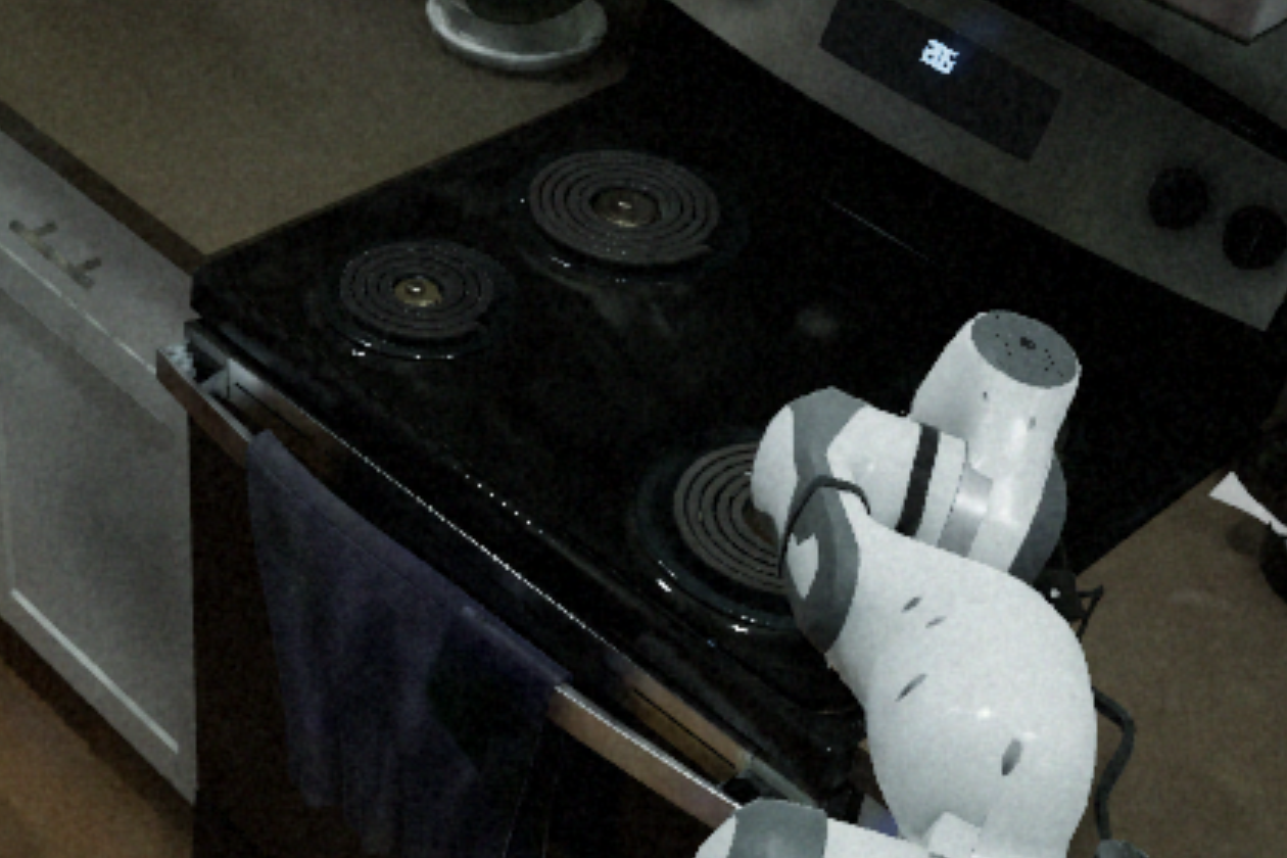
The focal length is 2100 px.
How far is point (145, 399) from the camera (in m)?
2.136
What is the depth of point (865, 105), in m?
1.952
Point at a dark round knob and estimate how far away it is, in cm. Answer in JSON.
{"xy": [1245, 237], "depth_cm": 173.0}
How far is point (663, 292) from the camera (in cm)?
194.9
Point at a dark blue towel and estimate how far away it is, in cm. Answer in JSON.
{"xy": [467, 795], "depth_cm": 177.4}
